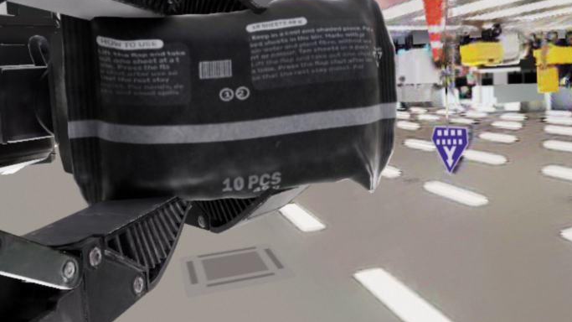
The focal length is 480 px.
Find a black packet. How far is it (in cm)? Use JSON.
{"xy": [142, 97], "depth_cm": 16.4}
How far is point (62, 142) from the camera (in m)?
0.272
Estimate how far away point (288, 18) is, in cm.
17.6
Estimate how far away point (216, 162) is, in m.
0.171
